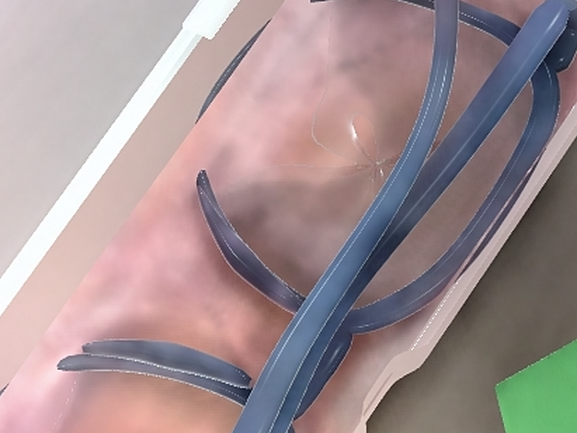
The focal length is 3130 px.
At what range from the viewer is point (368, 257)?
0.48 m

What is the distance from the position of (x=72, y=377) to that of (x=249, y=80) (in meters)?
0.06

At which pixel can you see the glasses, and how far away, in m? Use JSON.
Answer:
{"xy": [173, 412], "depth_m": 0.487}

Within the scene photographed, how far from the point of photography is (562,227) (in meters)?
0.50

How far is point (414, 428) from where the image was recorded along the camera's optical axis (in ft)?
1.61

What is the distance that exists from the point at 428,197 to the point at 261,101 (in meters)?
0.04

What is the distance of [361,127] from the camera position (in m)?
0.51

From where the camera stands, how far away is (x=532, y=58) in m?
0.50

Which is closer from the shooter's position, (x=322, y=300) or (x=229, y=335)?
(x=322, y=300)

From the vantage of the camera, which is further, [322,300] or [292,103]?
[292,103]

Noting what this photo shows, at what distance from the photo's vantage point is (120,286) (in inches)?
19.47

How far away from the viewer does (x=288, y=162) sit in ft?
1.66

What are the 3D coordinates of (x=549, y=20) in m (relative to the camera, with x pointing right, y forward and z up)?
(0.042, 0.500, 0.031)

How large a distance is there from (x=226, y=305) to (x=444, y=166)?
0.04 meters

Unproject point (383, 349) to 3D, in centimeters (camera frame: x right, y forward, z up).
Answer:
(1.5, 49.1, -2.1)

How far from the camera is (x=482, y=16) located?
0.51 m

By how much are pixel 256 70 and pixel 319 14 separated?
0.01 metres
